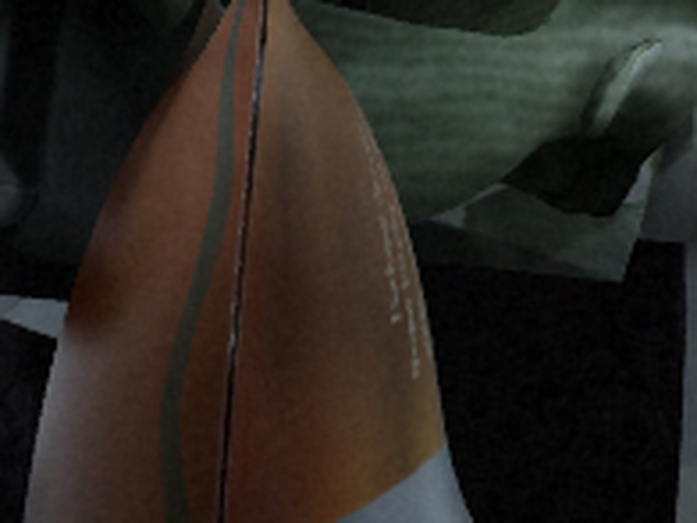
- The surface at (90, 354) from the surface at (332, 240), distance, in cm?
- 2 cm
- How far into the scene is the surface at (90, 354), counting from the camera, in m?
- 0.14 m
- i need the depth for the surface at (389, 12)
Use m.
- 0.51 m
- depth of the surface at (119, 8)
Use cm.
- 35 cm
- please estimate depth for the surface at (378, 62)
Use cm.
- 39 cm
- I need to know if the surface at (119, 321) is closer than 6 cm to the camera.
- no
